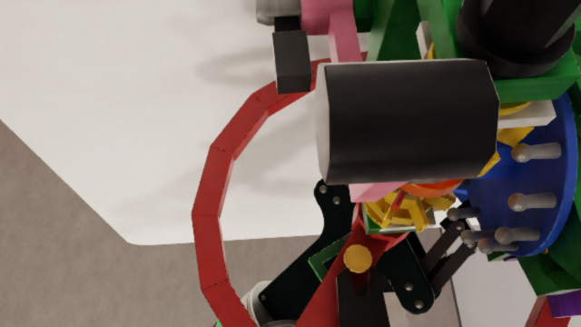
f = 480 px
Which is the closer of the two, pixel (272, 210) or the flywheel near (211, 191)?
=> The flywheel near (211, 191).
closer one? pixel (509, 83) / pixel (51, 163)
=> Pixel (509, 83).
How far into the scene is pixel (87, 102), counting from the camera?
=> Approx. 11.8 inches.
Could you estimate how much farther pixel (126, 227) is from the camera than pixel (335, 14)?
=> Approx. 15.7 inches.
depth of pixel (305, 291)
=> Approx. 11.1 inches.
